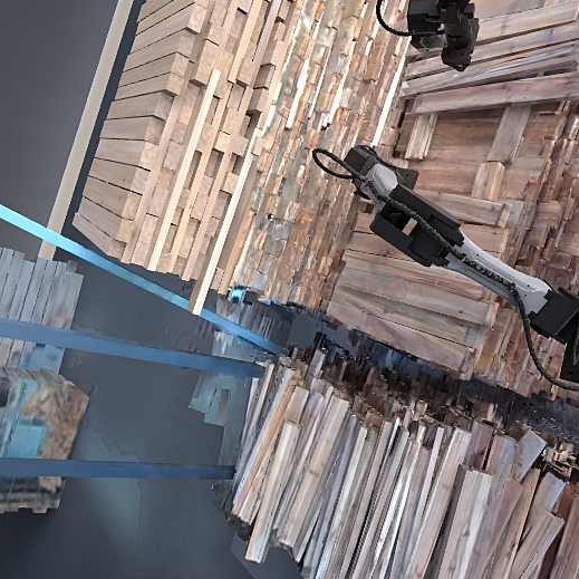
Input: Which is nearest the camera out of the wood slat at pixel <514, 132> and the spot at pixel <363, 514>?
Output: The wood slat at pixel <514, 132>
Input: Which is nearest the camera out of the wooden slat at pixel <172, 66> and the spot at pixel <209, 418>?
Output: The wooden slat at pixel <172, 66>
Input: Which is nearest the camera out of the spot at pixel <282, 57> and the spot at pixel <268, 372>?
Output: The spot at pixel <282, 57>
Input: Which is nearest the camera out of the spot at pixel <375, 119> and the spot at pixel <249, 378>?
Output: The spot at pixel <375, 119>
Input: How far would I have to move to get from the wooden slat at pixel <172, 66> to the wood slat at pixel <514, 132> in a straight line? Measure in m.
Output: ~0.81 m
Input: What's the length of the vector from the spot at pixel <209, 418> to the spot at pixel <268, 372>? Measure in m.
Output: ~0.41 m
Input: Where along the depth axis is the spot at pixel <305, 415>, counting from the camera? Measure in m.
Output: ~1.80 m
